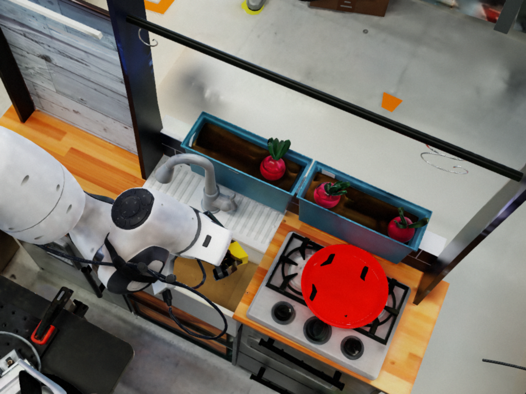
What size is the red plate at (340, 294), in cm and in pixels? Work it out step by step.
Real size ≈ 18.3 cm
Opposite edges: (301, 286), (388, 286)
Size in pixels = 388 − 301 = 87 px
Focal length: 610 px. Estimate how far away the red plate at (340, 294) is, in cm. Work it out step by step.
Distance from the camera = focal length × real size ÷ size in pixels = 610 × 18.3 ÷ 87 = 128.3 cm
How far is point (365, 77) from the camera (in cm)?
230.8
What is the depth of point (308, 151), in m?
2.14
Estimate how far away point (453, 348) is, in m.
1.84
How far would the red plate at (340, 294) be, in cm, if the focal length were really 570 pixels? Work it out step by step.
Distance from the camera = focal length × real size ÷ size in pixels = 570 × 18.3 ÷ 87 = 119.9 cm
